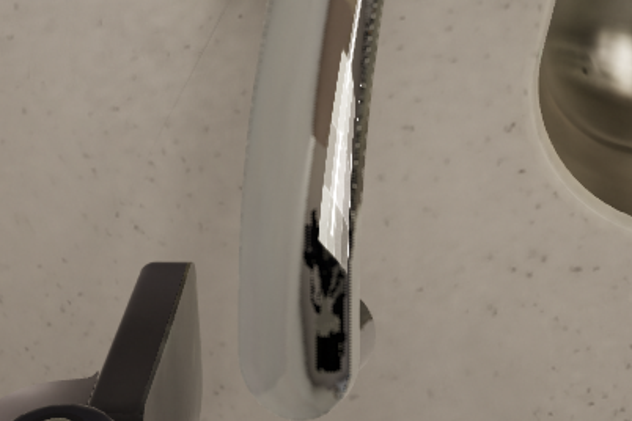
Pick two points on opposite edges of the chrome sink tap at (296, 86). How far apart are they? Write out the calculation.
Actual size ≈ 2.5 cm
Edges: (253, 83), (372, 92)
Size in the image = √((372 − 253)² + (92 − 83)²) = 119 px
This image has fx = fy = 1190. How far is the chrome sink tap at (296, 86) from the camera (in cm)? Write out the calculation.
Distance from the camera = focal length × actual size / size in the image = 1190 × 2.5 / 119 = 25.0 cm
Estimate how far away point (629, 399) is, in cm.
38.4
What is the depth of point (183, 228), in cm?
41.3
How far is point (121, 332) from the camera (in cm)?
13.7
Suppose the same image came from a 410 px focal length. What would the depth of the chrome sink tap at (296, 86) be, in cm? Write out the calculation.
Distance from the camera = focal length × actual size / size in the image = 410 × 2.5 / 119 = 8.6 cm
